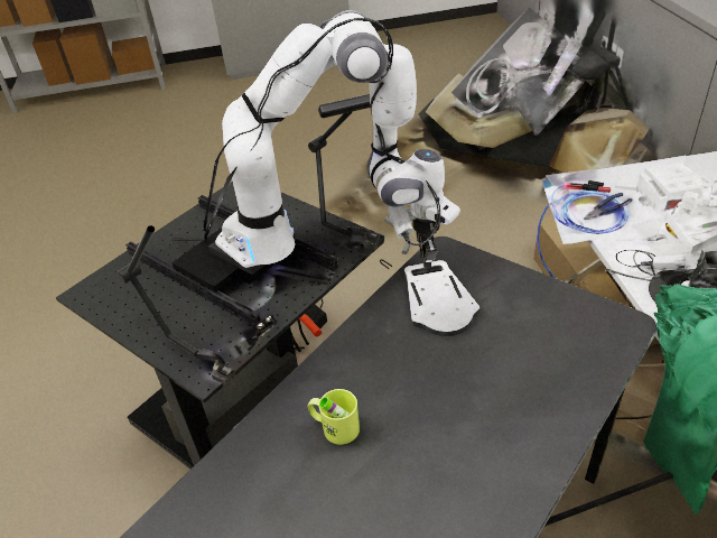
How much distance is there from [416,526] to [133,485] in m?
1.295

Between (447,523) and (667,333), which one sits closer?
(447,523)

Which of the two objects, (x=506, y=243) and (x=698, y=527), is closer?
(x=698, y=527)

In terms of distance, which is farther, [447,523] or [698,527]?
[698,527]

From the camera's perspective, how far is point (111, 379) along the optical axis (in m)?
2.657

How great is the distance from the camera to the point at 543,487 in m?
1.406

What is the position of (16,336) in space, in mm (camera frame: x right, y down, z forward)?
(-1474, 292, 2882)

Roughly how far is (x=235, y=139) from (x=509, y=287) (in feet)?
2.849

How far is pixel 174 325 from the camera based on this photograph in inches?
67.12

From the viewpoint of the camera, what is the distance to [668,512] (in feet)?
6.804

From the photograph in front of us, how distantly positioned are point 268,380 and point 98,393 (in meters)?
0.816

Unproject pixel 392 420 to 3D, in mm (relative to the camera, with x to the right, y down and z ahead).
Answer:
(80, 354, 1561)

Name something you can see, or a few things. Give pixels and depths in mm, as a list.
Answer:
- yellow-green mug (343, 426): 1475 mm
- silver metal plate (440, 297): 1836 mm
- pliers (596, 209): 2125 mm

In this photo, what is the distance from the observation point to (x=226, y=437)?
5.113 feet

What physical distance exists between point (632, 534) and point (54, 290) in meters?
2.578

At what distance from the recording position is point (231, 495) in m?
1.442

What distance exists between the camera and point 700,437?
161.0cm

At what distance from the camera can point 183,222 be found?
2.041 meters
